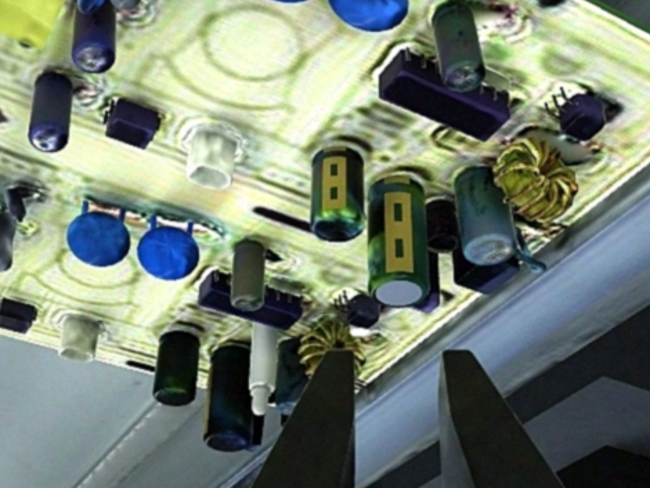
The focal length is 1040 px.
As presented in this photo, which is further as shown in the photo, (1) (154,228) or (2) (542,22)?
(1) (154,228)

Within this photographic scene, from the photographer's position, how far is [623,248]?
175mm

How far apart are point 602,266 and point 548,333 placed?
0.02 m

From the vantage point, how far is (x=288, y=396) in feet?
0.67

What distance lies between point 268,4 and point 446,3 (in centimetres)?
2.4

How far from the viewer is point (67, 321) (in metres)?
0.20

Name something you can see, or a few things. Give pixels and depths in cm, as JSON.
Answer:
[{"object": "tall green capacitor", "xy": [404, 273], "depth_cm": 15.6}, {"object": "white cylinder", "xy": [262, 336], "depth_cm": 20.0}, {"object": "short dark capacitor", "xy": [179, 382], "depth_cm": 20.1}]

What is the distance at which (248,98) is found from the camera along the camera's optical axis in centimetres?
15.5

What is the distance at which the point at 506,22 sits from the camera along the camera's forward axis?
142mm

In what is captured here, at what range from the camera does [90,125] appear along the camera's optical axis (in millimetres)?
160

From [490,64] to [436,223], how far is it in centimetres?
3.2

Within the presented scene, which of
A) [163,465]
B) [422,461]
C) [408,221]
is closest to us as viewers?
[408,221]

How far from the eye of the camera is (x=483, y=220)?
0.16 meters

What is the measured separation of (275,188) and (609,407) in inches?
9.04

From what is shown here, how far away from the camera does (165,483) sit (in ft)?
1.05

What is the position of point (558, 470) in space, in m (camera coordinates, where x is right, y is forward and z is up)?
(0.093, 0.408, -0.090)

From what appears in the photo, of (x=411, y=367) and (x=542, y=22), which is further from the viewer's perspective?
(x=411, y=367)

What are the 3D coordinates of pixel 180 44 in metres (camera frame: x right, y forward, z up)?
(-0.020, 0.146, 0.028)
